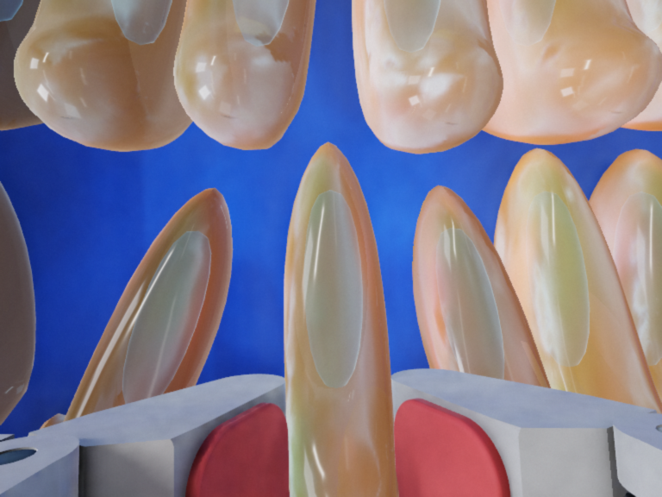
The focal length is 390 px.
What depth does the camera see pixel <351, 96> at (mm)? The estimated depth of pixel <351, 96> from the camera is 122 millimeters.
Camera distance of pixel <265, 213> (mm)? Measured from the camera, pixel <265, 213> is 127 millimeters away.
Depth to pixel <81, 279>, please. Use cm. Looking through the camera, pixel <81, 279> is about 12.7 centimeters away.
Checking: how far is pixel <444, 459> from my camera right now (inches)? The estimated depth of pixel <444, 459> from the camera is 2.9 inches.
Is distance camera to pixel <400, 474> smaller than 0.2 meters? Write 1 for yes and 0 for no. 1
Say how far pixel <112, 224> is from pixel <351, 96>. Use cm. The real-world distance between pixel <112, 224> and pixel <351, 96> is approximately 8.5 centimeters.
